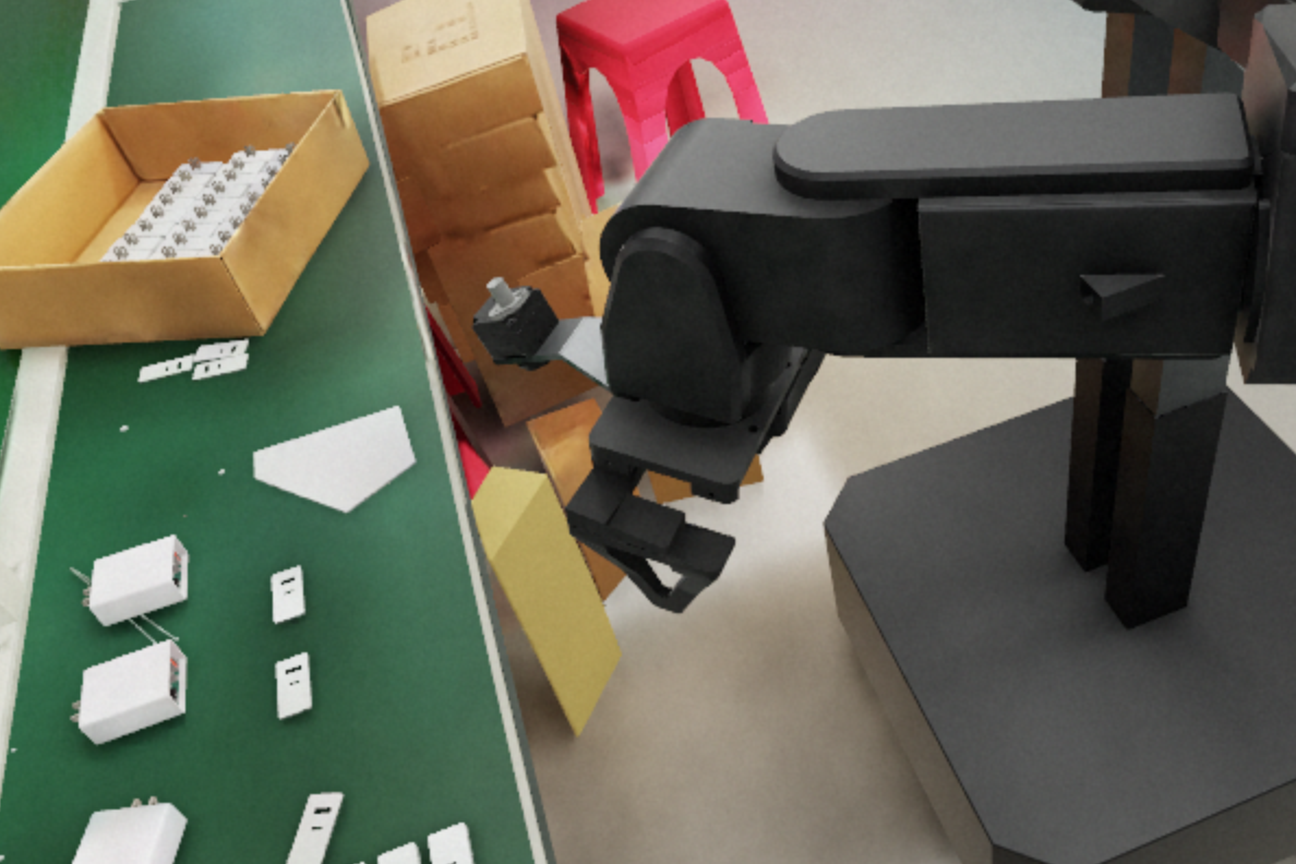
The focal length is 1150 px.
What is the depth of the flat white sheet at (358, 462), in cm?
94.7
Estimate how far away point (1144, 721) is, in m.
1.263
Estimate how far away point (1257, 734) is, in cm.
123.5
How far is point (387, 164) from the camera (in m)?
1.379
